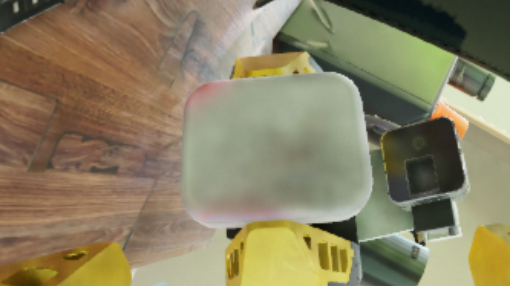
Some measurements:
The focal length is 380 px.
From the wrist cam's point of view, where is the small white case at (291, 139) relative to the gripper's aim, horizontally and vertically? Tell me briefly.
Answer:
0.1 centimetres to the left and 1.0 centimetres up, roughly.
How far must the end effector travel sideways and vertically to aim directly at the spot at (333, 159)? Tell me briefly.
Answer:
Approximately 1.3 centimetres to the right and 0.6 centimetres up.
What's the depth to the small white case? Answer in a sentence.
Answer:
It's about 12.6 centimetres away.
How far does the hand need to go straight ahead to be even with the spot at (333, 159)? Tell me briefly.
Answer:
Something like 3.7 centimetres.
